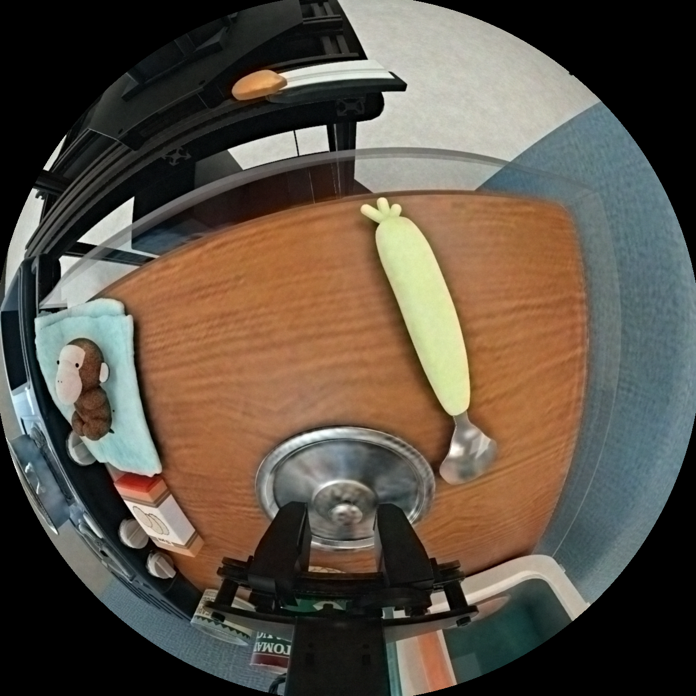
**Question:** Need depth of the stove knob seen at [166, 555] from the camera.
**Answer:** Approximately 5.2 inches.

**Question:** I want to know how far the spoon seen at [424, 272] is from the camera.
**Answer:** Approximately 3.2 inches.

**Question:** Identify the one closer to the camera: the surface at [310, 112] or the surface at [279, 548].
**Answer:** The surface at [279, 548].

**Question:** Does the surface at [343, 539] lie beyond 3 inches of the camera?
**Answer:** Yes.

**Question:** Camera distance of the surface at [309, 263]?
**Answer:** Approximately 4.0 inches.

